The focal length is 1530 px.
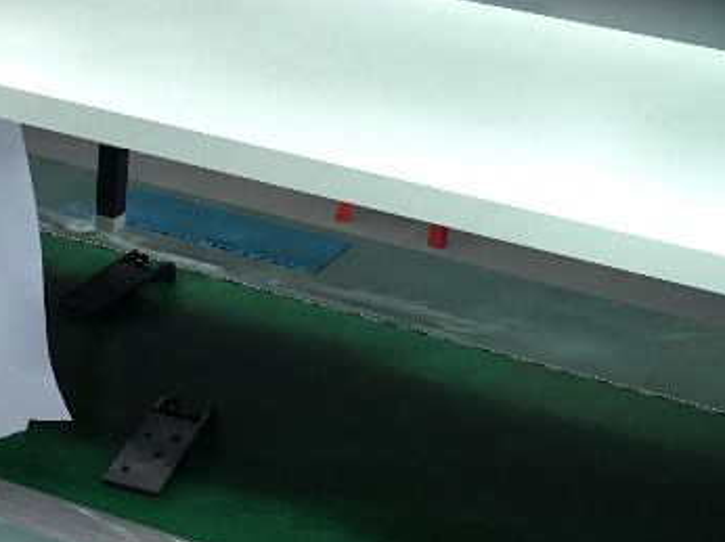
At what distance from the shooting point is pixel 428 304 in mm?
2604

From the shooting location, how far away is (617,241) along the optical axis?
145.1cm

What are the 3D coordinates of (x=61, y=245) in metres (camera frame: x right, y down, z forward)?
(-0.526, -0.044, 2.663)

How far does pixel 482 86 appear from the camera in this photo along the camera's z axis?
1.873 metres

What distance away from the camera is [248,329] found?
2.432 m

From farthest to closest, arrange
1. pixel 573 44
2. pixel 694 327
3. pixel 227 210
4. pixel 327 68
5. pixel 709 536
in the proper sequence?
pixel 227 210 > pixel 694 327 > pixel 573 44 > pixel 709 536 > pixel 327 68

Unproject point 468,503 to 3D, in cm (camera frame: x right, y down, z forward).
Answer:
(13.9, 30.5, 200.7)

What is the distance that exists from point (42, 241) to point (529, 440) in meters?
0.975

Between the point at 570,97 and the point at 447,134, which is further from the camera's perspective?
the point at 570,97

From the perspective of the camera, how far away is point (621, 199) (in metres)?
1.533

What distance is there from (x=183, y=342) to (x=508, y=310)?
1.934ft

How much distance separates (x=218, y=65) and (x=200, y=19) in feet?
0.731

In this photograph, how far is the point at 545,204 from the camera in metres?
1.494

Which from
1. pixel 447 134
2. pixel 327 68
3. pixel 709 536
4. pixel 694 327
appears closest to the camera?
pixel 447 134

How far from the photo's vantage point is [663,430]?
2284 millimetres

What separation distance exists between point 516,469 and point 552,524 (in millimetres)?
141

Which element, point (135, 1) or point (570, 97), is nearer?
point (570, 97)

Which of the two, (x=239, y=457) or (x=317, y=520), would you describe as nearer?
(x=317, y=520)

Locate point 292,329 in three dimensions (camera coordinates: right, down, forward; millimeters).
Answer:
(-113, 94, 2454)

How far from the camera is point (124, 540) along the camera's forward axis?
5.889ft

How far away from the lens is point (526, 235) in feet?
4.862

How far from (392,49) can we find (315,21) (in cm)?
14.6

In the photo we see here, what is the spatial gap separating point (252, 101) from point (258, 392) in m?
0.646
